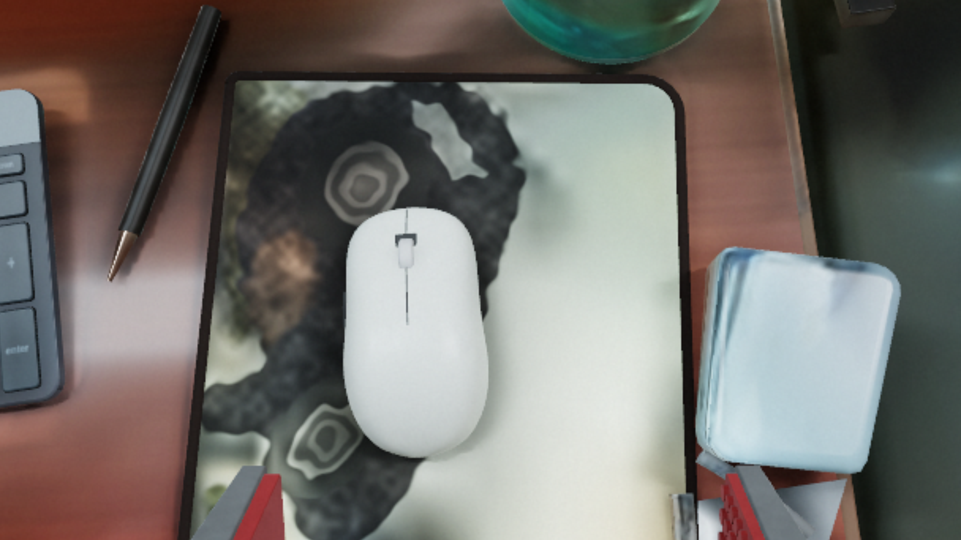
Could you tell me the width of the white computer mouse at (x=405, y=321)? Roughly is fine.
Approximately 6 centimetres
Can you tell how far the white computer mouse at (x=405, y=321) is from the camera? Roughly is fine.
Approximately 39 centimetres
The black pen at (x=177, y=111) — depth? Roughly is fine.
Approximately 45 centimetres
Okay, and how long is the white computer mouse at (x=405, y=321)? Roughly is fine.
Approximately 10 centimetres
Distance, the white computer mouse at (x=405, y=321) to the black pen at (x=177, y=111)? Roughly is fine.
Approximately 15 centimetres
